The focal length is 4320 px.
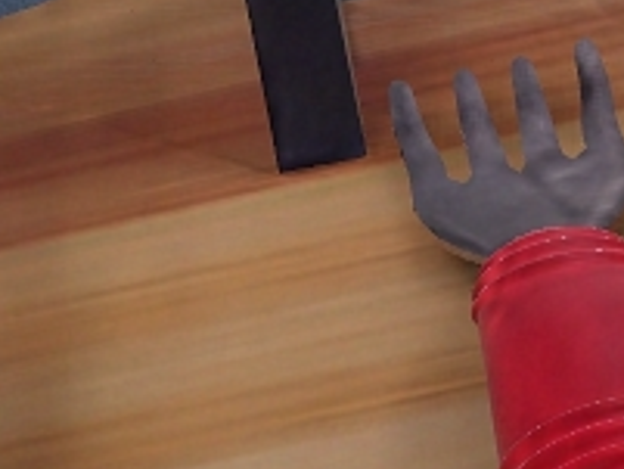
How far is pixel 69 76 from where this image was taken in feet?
1.801

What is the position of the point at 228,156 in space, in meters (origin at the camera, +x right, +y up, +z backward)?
(-0.010, 0.009, -0.518)

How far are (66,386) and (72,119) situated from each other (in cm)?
6.8

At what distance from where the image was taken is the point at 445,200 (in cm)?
49.1

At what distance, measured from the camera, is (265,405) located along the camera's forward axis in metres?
0.463

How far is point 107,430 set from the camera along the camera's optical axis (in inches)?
18.35

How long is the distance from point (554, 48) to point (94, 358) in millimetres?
78

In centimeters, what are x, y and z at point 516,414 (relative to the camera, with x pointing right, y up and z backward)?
(2.0, -1.7, -42.0)

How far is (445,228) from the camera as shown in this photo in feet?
1.581

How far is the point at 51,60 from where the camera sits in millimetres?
554

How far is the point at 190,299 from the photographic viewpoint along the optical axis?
48.8 cm

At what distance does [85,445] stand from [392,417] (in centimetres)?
3.4

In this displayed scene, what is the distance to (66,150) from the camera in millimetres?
530

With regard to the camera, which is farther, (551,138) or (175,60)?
(175,60)

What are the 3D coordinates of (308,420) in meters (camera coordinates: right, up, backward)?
(0.000, -0.020, -0.458)

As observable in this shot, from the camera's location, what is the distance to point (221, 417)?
46.3 centimetres

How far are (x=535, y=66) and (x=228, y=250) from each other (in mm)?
49

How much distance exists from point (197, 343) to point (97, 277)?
0.024 m
